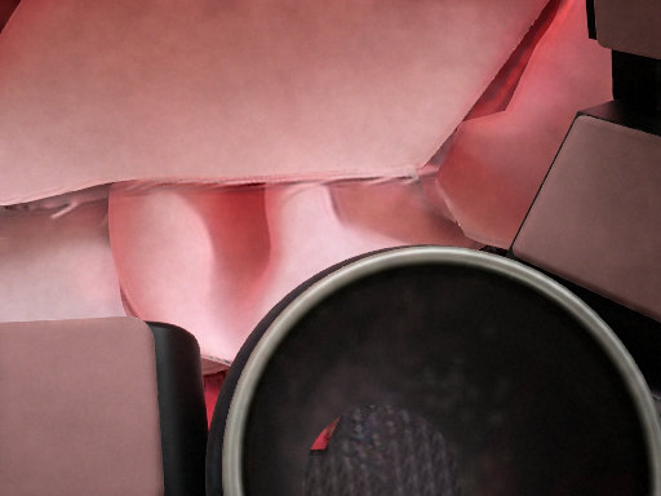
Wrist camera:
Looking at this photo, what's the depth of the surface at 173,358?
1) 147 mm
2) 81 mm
2
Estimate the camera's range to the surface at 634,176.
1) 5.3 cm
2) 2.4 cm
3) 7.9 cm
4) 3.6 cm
3
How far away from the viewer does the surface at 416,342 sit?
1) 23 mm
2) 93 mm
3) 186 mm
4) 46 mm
2
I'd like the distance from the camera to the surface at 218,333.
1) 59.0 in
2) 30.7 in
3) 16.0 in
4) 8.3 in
4
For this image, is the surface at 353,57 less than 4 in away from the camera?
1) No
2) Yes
1
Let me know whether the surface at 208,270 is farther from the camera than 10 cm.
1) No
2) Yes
2
